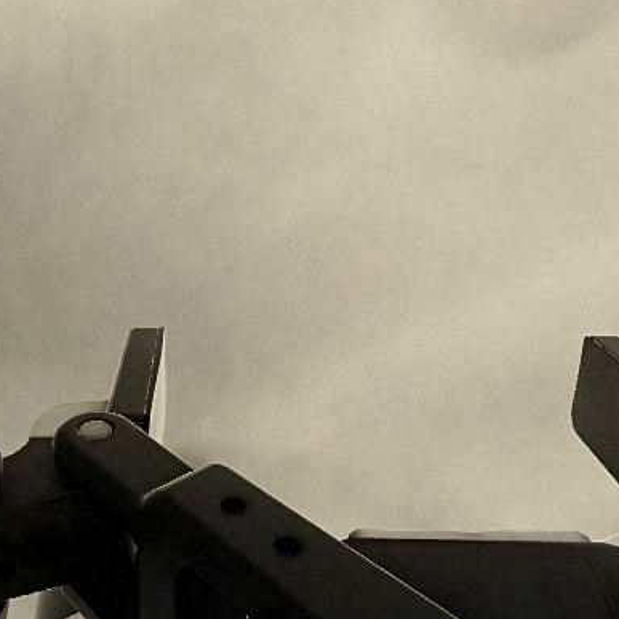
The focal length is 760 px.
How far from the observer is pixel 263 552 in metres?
0.082

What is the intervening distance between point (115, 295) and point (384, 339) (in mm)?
127

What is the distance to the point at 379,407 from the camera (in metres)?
0.380

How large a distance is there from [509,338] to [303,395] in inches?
3.99

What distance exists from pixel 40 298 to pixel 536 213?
227 millimetres

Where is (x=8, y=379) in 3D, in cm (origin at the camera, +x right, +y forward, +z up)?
(-14.2, 35.0, -3.3)

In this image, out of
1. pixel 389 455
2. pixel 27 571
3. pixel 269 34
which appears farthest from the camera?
pixel 389 455

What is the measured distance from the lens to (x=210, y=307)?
0.348 m

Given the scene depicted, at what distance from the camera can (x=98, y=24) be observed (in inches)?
11.49

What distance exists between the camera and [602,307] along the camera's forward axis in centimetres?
37.2

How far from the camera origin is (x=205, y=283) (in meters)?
0.343

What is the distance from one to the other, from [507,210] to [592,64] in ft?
0.231

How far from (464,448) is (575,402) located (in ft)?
0.766

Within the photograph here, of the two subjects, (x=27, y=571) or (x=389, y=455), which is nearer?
(x=27, y=571)

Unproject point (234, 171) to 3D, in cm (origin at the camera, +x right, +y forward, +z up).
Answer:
(-3.3, 32.4, 6.0)

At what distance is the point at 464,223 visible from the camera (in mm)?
347

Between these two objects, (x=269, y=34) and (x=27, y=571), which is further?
(x=269, y=34)

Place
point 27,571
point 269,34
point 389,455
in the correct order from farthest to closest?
point 389,455, point 269,34, point 27,571

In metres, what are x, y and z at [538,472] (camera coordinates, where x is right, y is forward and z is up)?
(0.113, 0.406, -0.080)

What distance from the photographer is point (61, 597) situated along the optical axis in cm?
28.1

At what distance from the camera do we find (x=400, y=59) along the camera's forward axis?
1.029 ft

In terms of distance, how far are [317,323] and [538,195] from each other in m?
0.114
